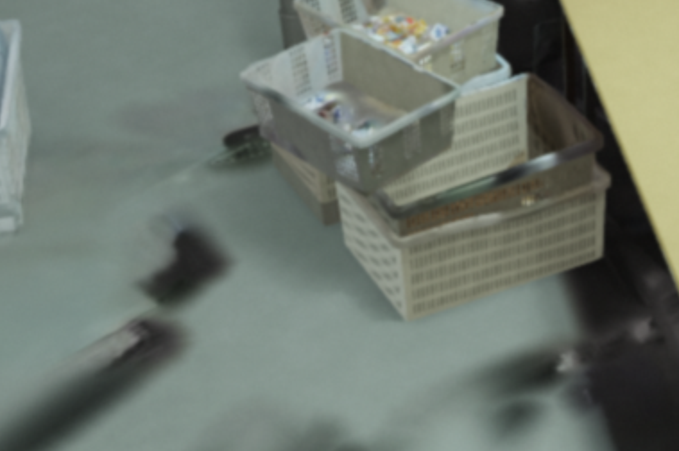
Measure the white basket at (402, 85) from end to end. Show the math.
True span ~ 52.1 cm
Edge pixels: (259, 62), (435, 152)
Span in pixels = sqrt((435 - 259)**2 + (152 - 62)**2) = 198 px
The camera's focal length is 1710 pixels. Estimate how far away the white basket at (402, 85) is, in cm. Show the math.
Depth = focal length * true span / span in pixels = 1710 * 52.1 / 198 = 450.0 cm
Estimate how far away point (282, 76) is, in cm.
439.3
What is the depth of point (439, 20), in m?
4.720
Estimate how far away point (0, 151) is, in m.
4.508
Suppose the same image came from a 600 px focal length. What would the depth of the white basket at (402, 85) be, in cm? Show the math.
Depth = focal length * true span / span in pixels = 600 * 52.1 / 198 = 157.9 cm
